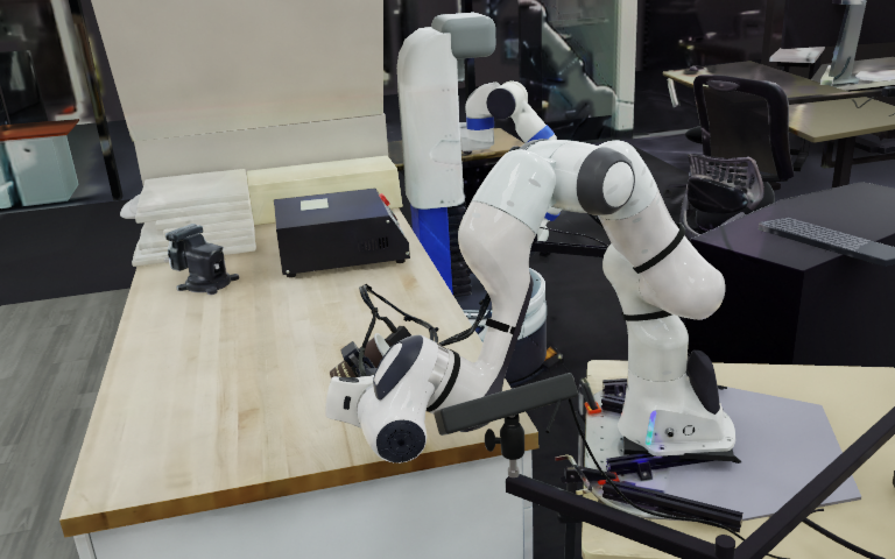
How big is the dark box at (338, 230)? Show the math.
True span ~ 33.3 cm
Edges: (277, 239), (399, 222)
Apparent span = sqrt((399 - 277)**2 + (239 - 222)**2) = 123 px
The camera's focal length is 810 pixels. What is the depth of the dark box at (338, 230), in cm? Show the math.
Distance = focal length * true span / apparent span = 810 * 33.3 / 123 = 219.3 cm
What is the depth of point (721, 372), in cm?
187.8
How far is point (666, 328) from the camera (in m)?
1.503
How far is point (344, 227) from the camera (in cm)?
217.4
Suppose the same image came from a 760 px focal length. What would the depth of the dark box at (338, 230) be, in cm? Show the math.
Distance = focal length * true span / apparent span = 760 * 33.3 / 123 = 205.8 cm
